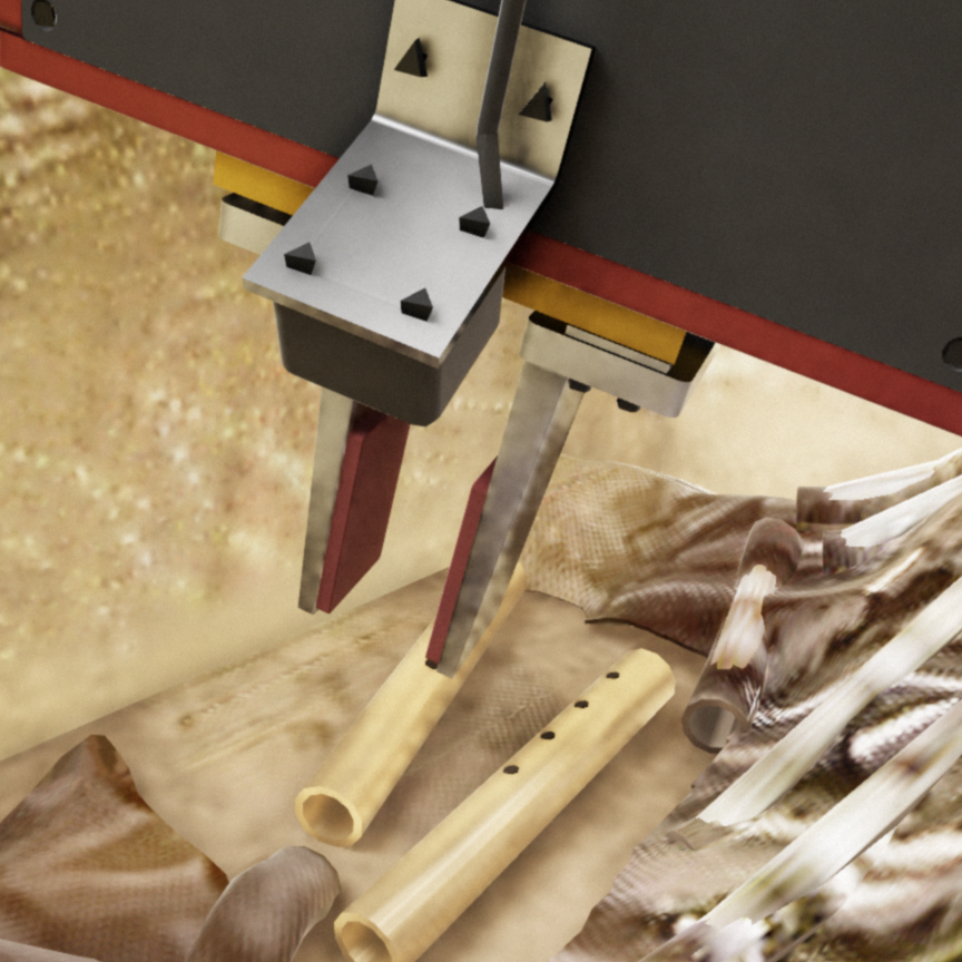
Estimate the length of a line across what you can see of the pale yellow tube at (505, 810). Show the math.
True span ≈ 1.5 cm
Endpoints: (480, 786), (534, 838)
Span in pixels = √((534 - 480)² + (838 - 786)²) = 75 px
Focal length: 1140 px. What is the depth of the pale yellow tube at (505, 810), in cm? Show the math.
Depth = focal length · true span / span in pixels = 1140 · 1.5 / 75 = 22.8 cm
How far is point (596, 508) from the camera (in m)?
0.334
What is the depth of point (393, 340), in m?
0.136
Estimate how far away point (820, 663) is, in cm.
25.6
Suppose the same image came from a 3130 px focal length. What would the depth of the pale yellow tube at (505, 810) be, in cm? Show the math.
Depth = focal length · true span / span in pixels = 3130 · 1.5 / 75 = 62.6 cm
